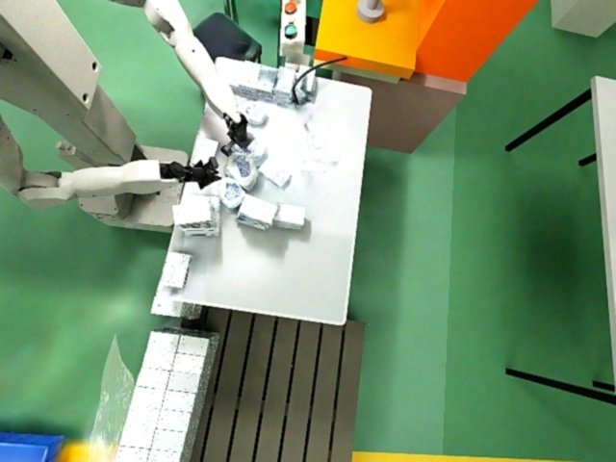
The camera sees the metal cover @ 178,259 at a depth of 4.4 feet.
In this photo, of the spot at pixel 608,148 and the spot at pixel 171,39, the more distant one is the spot at pixel 608,148.
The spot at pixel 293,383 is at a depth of 6.2 feet.
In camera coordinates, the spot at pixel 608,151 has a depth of 5.8 feet.
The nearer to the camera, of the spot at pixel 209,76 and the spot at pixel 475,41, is the spot at pixel 209,76.
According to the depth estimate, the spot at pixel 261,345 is 6.3 feet from the camera.
